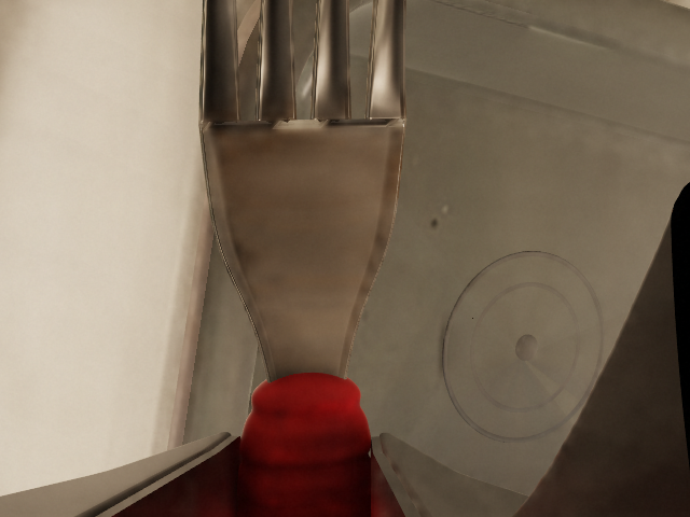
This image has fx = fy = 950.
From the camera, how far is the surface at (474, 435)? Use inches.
Roughly 11.1 inches.
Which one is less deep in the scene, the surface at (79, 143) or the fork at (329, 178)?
The fork at (329, 178) is closer.
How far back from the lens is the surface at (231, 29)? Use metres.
The camera is 0.111 metres from the surface at (231, 29).
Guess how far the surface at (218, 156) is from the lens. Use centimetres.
Maybe 11.4 centimetres.
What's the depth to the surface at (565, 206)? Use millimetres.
Roughly 288 millimetres.
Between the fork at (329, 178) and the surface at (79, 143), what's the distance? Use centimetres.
Straight line: 6.7 centimetres.
